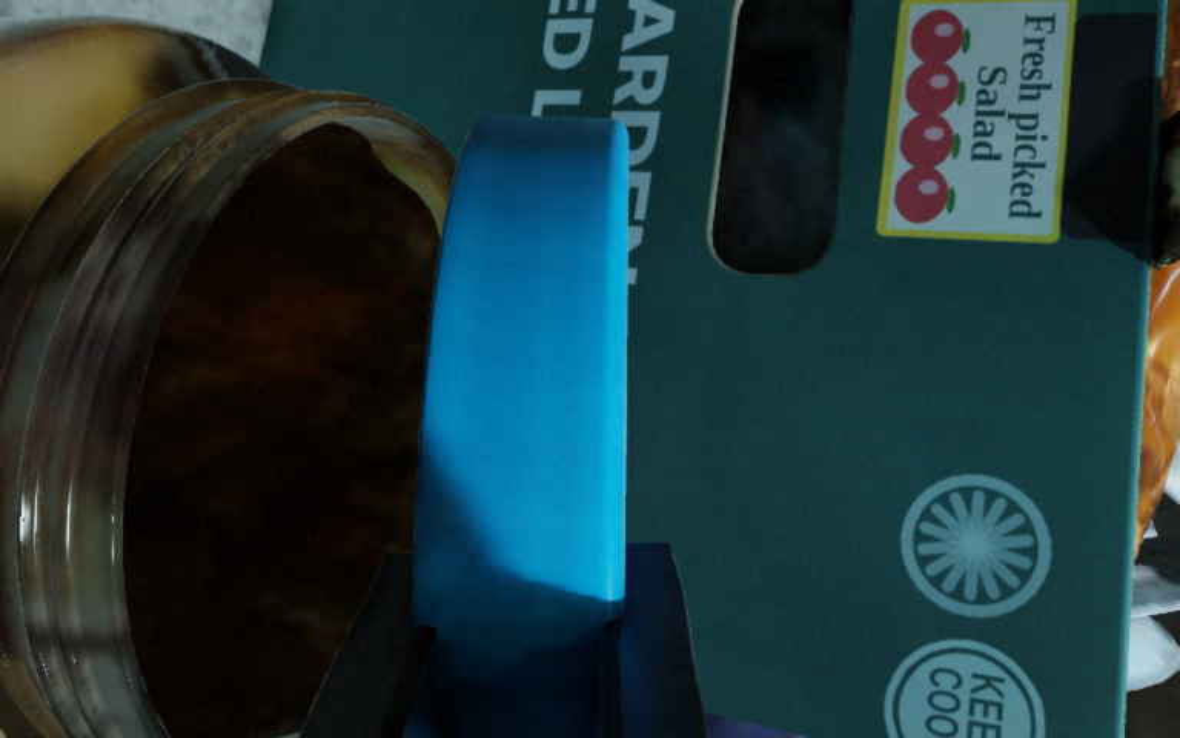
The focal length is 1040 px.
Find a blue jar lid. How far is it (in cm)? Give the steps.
Position in the image: (486, 574)
Endpoints: (419, 425), (626, 427)
Size in pixels = √((626 - 419)² + (427 - 425)²) = 207 px
Actual size ≈ 1.6 cm
Distance from the camera = focal length · actual size / size in pixels = 1040 · 1.6 / 207 = 8.0 cm
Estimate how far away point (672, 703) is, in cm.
6.8
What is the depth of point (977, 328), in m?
0.28
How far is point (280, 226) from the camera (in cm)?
16.6
